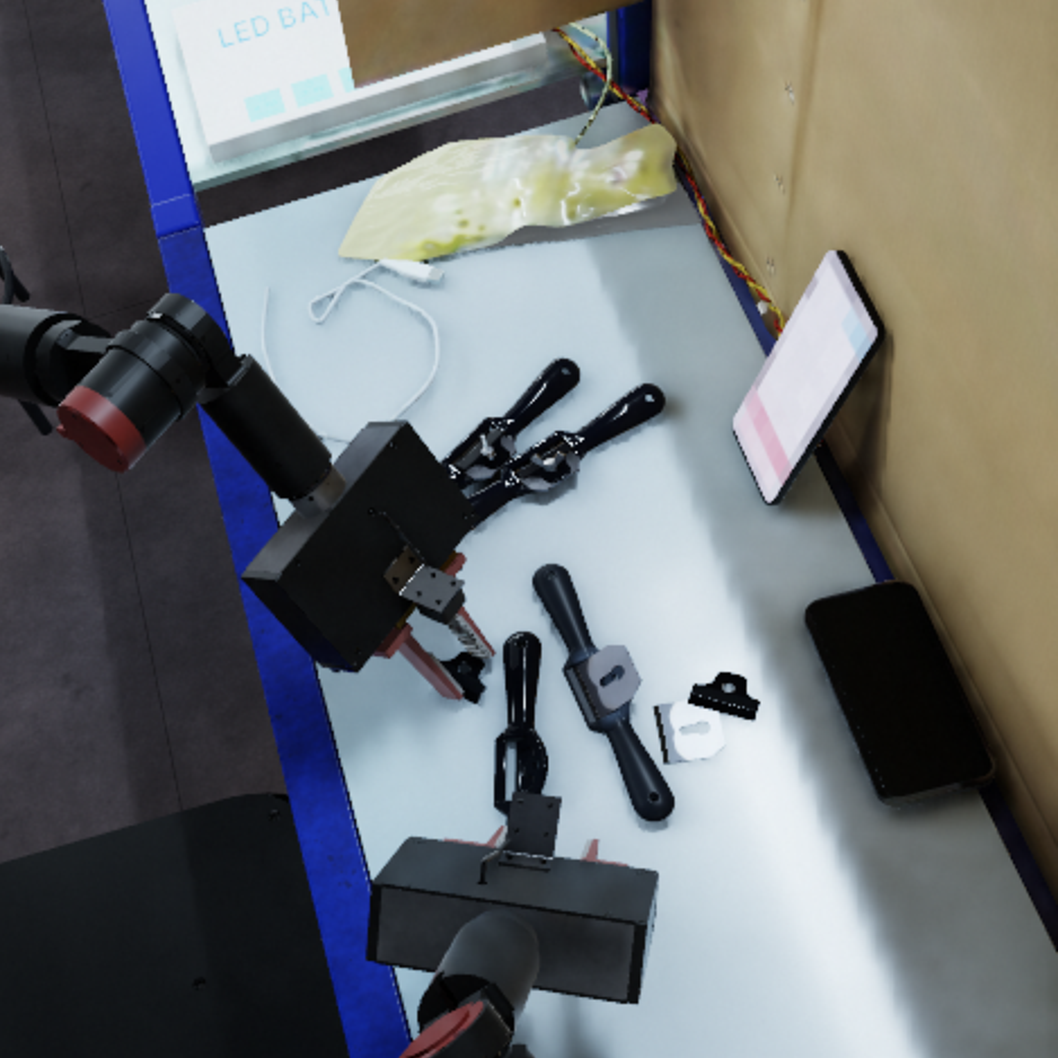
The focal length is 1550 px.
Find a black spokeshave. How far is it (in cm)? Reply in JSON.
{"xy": [519, 732], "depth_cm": 103.3}
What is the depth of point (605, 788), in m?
1.014
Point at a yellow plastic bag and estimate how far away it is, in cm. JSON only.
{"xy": [445, 195], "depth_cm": 125.4}
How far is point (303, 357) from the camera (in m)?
1.232
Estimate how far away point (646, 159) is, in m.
1.242
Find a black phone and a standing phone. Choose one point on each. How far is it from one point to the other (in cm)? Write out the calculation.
Black phone: at (894, 727), depth ≈ 98.5 cm
Standing phone: at (806, 368), depth ≈ 102.4 cm
Gap across the image ≈ 24.0 cm
Depth gap = 102.4 − 98.5 = 3.9 cm
Straight-line distance = √(gap across the image² + depth gap²) = √(24.0² + 3.9²) = 24.3 cm
